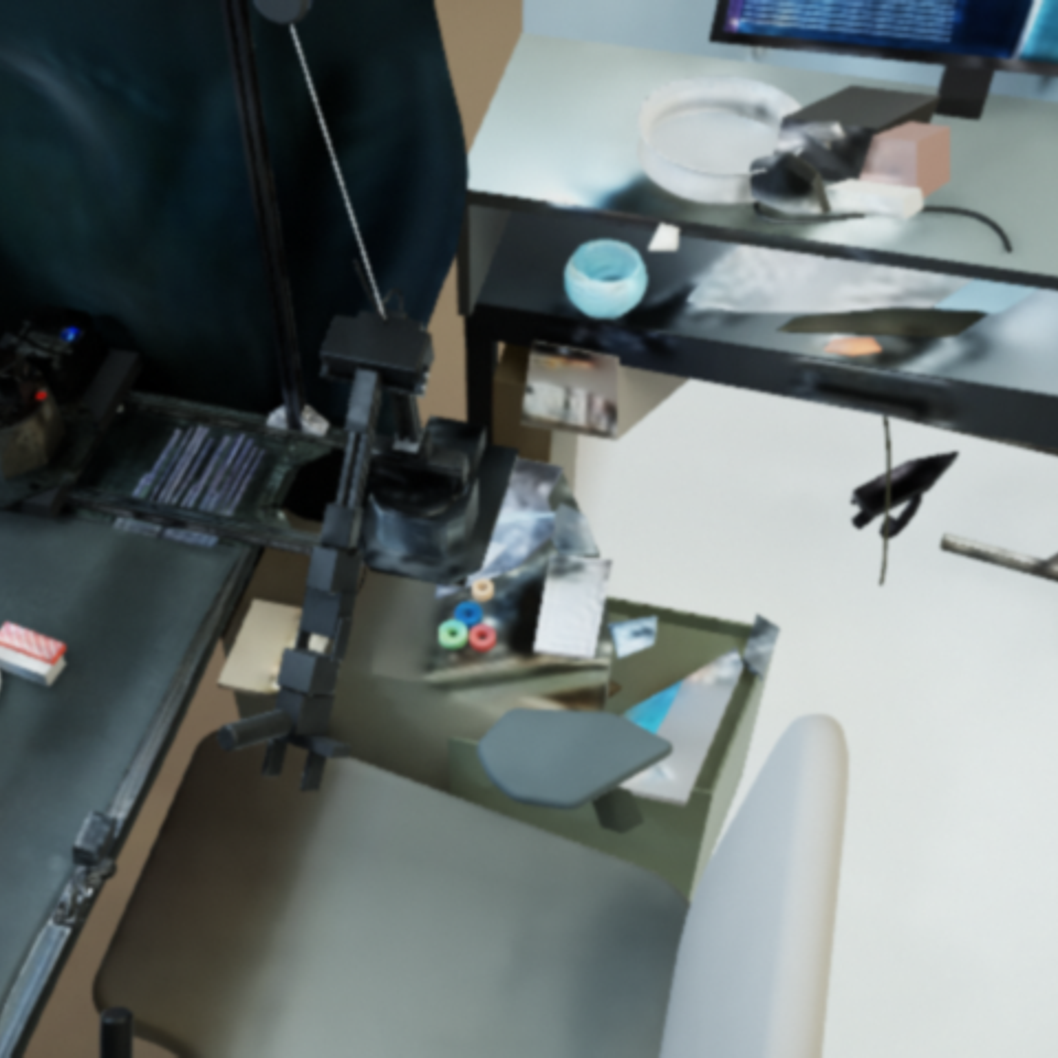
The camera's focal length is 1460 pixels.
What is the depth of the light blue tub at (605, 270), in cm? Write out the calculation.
Real size ≈ 10.7 cm
Edge pixels: (564, 279), (645, 279)
Size in pixels = 645 - 564 = 81 px
Depth = focal length * real size / size in pixels = 1460 * 10.7 / 81 = 192.9 cm
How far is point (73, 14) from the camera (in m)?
1.461
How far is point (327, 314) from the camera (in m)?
1.706
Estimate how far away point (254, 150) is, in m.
1.501
